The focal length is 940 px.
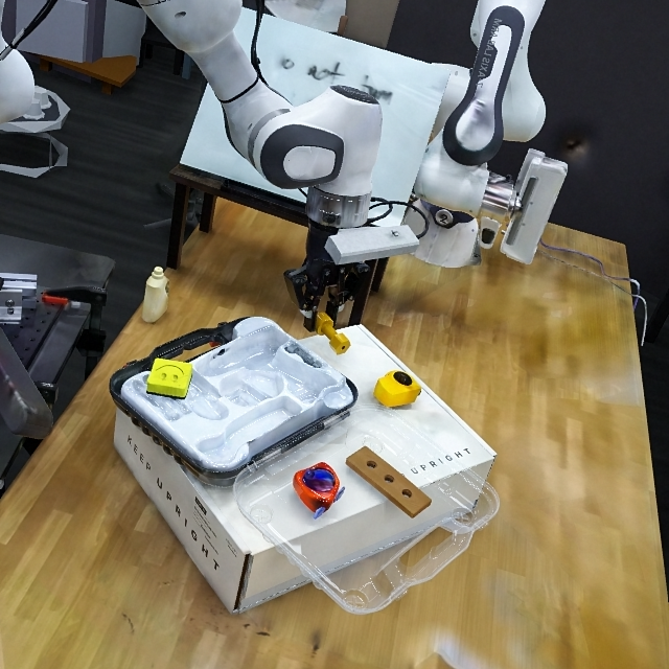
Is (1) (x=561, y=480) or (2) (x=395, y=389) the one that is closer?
(2) (x=395, y=389)

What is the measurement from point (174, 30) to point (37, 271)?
0.696 meters

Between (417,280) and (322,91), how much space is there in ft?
1.464

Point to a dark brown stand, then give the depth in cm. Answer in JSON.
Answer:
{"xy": [184, 172], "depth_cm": 162.5}

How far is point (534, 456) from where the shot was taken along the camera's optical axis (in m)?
1.516

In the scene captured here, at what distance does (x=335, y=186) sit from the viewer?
4.114ft

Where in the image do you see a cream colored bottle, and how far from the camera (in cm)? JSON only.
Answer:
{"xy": [159, 300], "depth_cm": 156.7}

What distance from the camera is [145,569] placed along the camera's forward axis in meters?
1.176

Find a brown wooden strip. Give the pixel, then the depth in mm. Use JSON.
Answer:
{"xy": [410, 506], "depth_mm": 1181}

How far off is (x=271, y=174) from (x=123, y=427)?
0.402m

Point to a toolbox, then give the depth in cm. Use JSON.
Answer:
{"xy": [262, 488], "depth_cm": 115.3}

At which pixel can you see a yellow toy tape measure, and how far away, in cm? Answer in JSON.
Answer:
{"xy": [397, 384], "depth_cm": 134.9}

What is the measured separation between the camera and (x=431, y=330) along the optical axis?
174.9 cm

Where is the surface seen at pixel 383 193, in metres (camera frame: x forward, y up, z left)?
(1.608, 0.241, -0.083)

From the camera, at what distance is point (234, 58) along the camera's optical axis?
1.212 metres

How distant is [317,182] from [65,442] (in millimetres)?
510

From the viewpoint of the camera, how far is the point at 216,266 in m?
1.774

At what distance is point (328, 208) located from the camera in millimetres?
1269

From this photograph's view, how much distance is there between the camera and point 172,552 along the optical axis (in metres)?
1.206

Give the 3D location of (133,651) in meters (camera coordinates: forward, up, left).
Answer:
(1.079, -0.364, 0.231)

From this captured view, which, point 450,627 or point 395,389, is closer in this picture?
point 450,627

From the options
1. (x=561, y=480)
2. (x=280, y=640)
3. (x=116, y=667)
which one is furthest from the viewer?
(x=561, y=480)

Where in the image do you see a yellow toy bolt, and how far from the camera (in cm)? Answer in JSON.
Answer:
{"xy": [322, 329], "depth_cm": 138.8}
